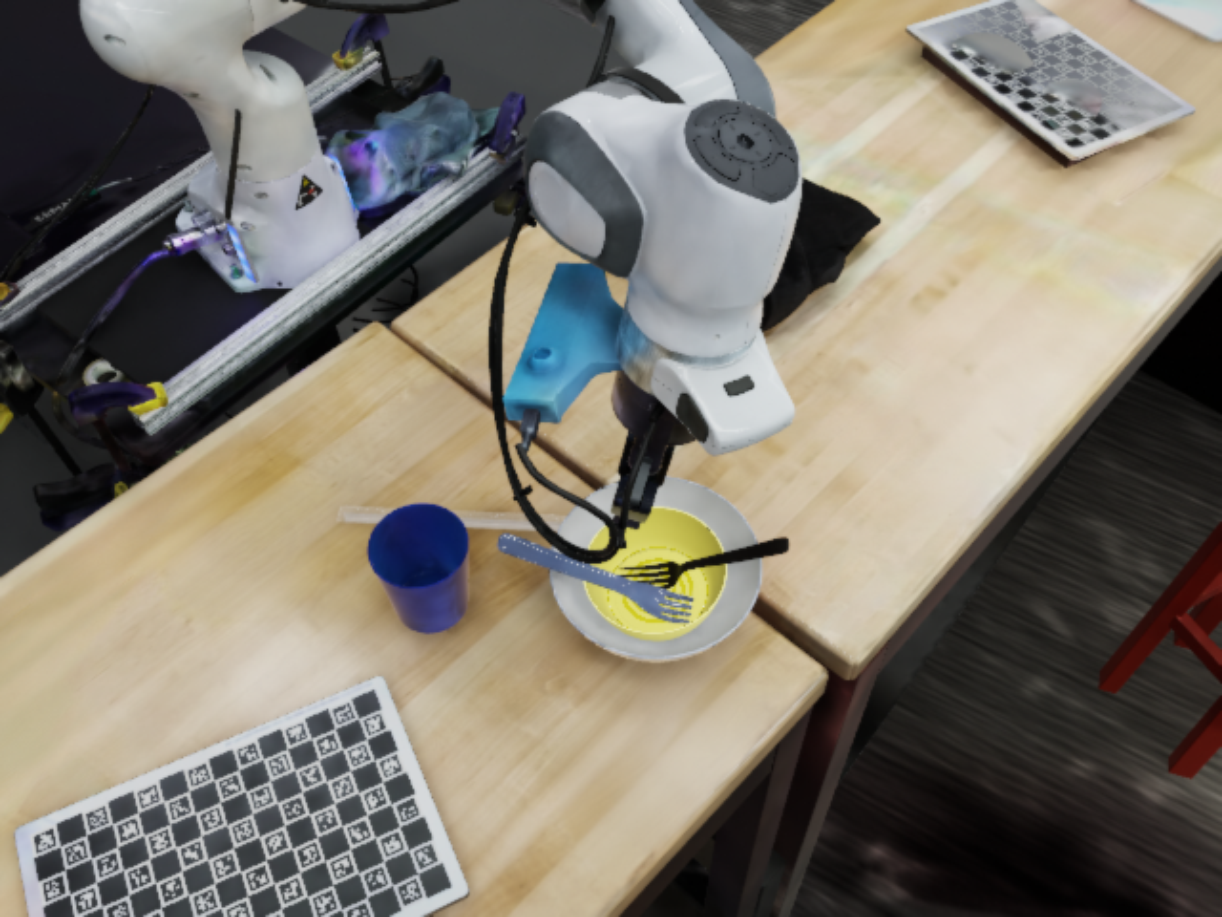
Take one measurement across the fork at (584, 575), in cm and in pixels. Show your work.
Physical size ~ 17.4 cm
Opposite edges: (496, 545), (691, 613)
Size in the image = sqrt((691 - 496)**2 + (613 - 545)**2) = 207 px
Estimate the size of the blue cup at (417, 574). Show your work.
Physical size ~ 11.1 cm
Opposite edges: (416, 504), (419, 631)
Size in the image = sqrt((419 - 416)**2 + (631 - 504)**2) = 127 px
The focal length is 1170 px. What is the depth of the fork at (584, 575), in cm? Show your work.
Distance = focal length * physical size / size in the image = 1170 * 17.4 / 207 = 98.3 cm
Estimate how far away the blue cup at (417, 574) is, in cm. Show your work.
Distance = focal length * physical size / size in the image = 1170 * 11.1 / 127 = 102.3 cm
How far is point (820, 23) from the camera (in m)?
1.549
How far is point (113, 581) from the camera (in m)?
1.051
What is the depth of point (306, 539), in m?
1.075
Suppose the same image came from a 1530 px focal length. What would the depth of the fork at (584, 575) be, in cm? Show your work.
Distance = focal length * physical size / size in the image = 1530 * 17.4 / 207 = 128.6 cm
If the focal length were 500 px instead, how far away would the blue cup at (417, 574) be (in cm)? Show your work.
Distance = focal length * physical size / size in the image = 500 * 11.1 / 127 = 43.7 cm
